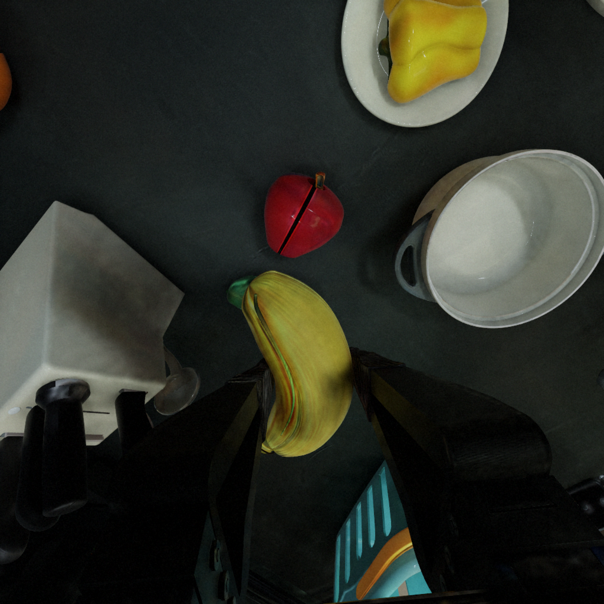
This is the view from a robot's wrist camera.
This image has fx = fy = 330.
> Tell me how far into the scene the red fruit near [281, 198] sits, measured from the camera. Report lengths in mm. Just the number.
205
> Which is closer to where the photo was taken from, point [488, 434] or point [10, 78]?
point [488, 434]
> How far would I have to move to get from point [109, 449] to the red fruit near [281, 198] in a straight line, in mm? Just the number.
326
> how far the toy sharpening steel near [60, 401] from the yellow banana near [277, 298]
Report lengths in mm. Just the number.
121
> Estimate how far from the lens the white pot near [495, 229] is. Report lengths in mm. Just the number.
263
